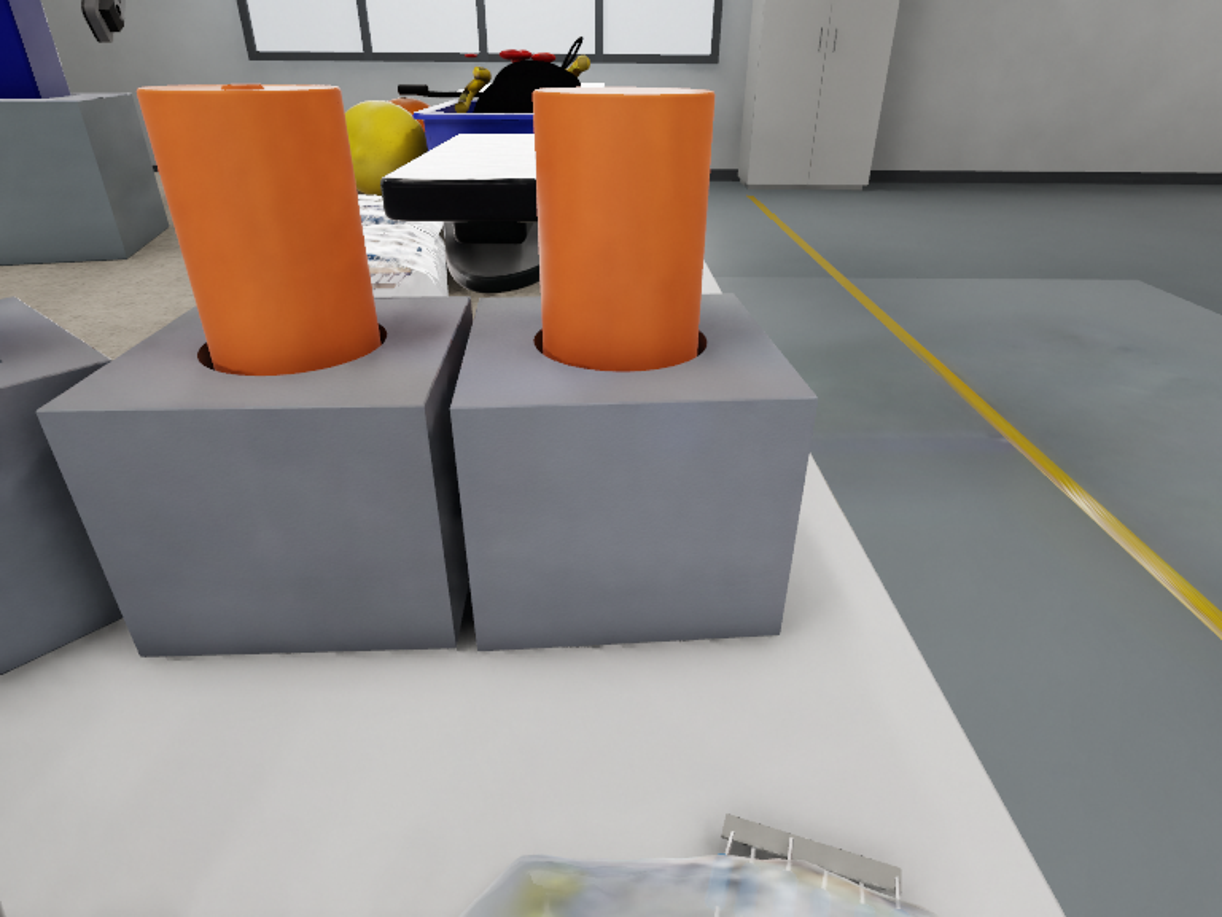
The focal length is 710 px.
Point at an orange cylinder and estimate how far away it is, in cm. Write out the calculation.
Position in the image: (607, 183)
Edge pixels: (537, 230), (706, 230)
Span in the image = 706 - 537 = 169 px
Real span ~ 4.3 cm
Depth = focal length * real span / span in the image = 710 * 4.3 / 169 = 18.1 cm
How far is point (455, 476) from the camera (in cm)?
20.9
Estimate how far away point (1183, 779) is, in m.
0.971
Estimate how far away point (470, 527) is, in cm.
18.3
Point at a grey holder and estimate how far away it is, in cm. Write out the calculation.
Position in the image: (675, 527)
Edge pixels: (458, 475), (808, 463)
Span in the image = sqrt((808 - 458)**2 + (475 - 463)**2) = 350 px
Real span ~ 8.8 cm
Depth = focal length * real span / span in the image = 710 * 8.8 / 350 = 17.9 cm
